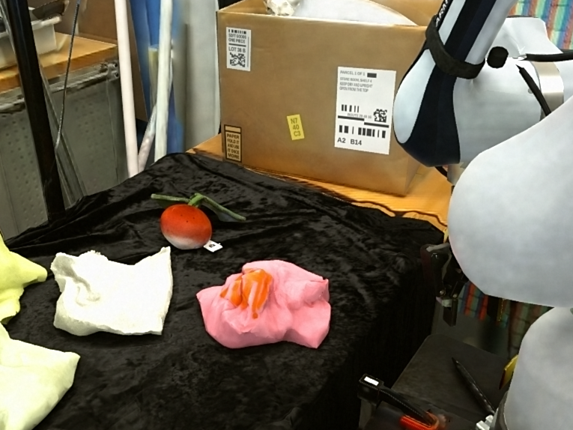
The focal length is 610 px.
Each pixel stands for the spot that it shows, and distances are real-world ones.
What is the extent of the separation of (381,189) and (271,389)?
0.556 metres

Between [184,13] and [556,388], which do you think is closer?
[556,388]

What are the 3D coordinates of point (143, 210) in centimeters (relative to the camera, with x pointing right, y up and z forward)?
(-25.4, 0.7, 106.9)

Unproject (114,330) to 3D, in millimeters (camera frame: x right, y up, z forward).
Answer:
(-222, -149, 774)

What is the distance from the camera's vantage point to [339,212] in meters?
1.087

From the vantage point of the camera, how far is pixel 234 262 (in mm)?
954

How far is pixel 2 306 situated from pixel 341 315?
470 mm

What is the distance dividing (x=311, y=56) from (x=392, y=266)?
41.5 cm

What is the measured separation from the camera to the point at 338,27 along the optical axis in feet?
3.497

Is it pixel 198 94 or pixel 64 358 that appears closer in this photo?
pixel 64 358

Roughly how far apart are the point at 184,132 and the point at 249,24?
91.3cm

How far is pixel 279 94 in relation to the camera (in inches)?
45.94

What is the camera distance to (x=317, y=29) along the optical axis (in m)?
1.081

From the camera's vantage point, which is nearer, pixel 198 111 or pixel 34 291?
pixel 34 291

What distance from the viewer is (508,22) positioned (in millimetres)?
614

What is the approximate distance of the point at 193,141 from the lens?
1.987 m

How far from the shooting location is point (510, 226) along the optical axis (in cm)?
35.7
